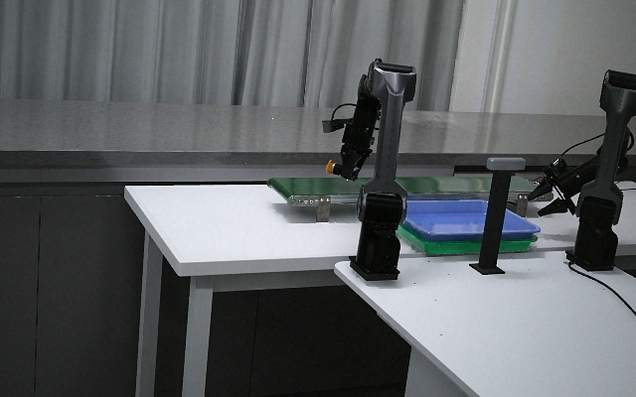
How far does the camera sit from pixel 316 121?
3.032 meters

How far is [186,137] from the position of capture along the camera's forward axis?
8.667 feet

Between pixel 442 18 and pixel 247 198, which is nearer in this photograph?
pixel 247 198

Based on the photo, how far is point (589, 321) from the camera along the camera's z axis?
1.941 metres

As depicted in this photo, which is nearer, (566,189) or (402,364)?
(566,189)

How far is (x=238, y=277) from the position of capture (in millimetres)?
2111

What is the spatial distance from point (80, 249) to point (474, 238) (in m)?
0.996

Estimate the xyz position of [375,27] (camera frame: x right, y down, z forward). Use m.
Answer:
(0.194, -0.583, 3.320)

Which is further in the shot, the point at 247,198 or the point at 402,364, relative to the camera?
the point at 402,364

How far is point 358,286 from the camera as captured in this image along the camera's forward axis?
198.9cm

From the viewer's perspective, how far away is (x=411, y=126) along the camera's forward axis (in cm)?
312.0

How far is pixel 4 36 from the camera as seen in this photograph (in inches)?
110.93

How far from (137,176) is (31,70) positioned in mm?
689

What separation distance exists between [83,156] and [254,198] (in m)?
0.436

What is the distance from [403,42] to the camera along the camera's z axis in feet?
11.200

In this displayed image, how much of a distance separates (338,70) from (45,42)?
37.98 inches

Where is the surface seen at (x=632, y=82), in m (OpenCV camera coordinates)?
(0.690, -0.254, 2.142)
